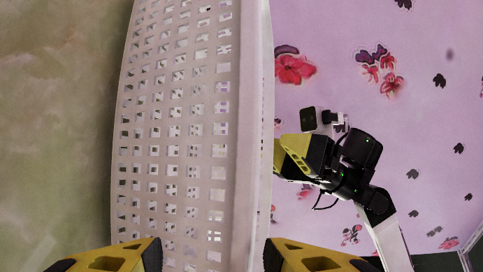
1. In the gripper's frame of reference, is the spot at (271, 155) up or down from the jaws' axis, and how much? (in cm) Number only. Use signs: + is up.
-6.3
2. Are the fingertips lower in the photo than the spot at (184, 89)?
yes
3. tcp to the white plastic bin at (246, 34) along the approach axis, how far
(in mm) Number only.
38
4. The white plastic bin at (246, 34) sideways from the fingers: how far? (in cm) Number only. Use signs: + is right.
1.5
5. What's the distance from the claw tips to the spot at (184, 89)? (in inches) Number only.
3.2
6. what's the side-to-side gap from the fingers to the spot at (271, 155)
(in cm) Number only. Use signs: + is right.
8.5
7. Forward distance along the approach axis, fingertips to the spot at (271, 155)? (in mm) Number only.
240
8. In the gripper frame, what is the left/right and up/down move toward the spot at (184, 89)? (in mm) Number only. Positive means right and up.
-15, 54
